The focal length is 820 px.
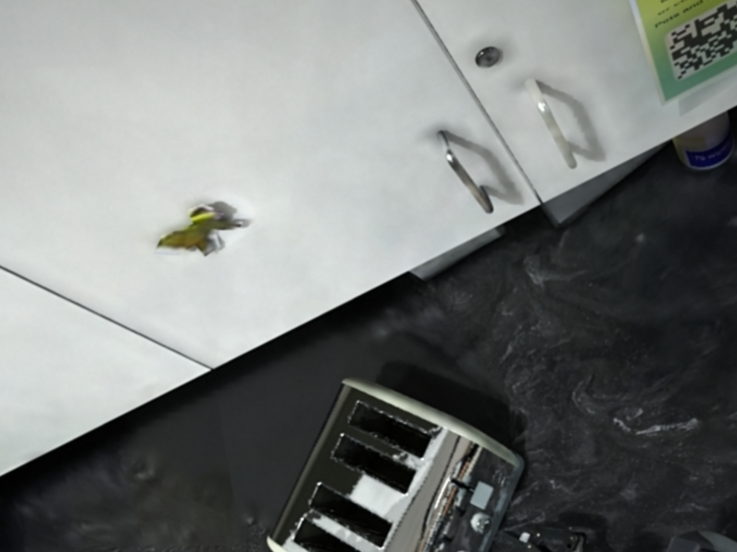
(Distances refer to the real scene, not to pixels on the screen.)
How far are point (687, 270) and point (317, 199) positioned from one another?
0.69 meters

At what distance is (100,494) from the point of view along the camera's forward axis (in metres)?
1.52

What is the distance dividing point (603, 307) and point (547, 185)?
48.6 cm

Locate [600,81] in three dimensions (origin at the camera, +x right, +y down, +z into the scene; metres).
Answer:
(0.191, -0.160, 0.681)

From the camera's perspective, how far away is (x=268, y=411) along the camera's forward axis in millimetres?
1419

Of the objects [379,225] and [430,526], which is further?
[430,526]

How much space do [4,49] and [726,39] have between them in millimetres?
548

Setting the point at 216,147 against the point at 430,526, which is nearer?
the point at 216,147

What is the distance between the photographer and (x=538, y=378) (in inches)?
48.18

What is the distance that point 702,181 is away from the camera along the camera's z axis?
122.6 centimetres

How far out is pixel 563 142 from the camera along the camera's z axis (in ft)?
2.23

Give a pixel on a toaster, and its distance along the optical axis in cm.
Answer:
[363,534], 107.4 cm

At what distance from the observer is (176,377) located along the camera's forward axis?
914 mm

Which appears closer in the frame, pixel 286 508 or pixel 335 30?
pixel 335 30

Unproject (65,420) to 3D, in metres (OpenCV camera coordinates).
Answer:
(-0.344, 0.164, 0.930)

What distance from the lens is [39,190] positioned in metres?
0.62

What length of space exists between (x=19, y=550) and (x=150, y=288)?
3.447ft

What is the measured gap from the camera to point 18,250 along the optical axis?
26.31 inches
